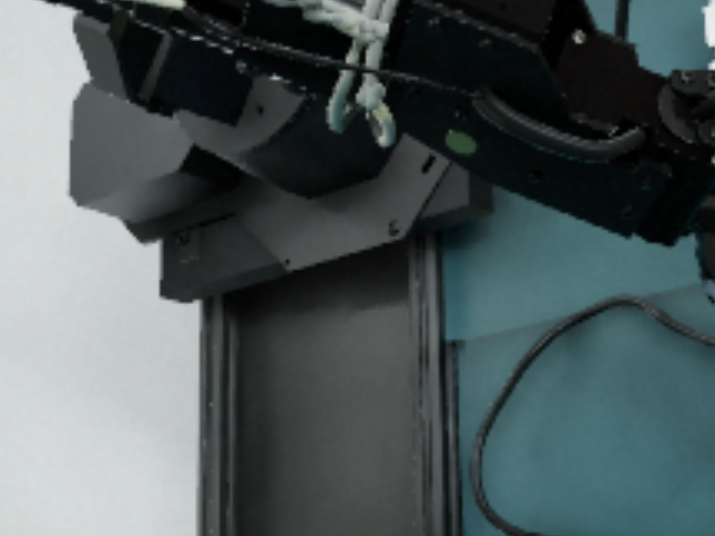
Query: Depth estimate for the black usb cable seen at (696, 334), please.
Result: Approx. 69.2 cm.
Query: does the camera sit more than 50 cm from the spot at pixel (334, 254)
Answer yes or no.
Result: Yes.
Query: Any idea how far the black usb cable seen at (696, 334) is from the spot at pixel (181, 144)?
Result: Approx. 33.2 cm.
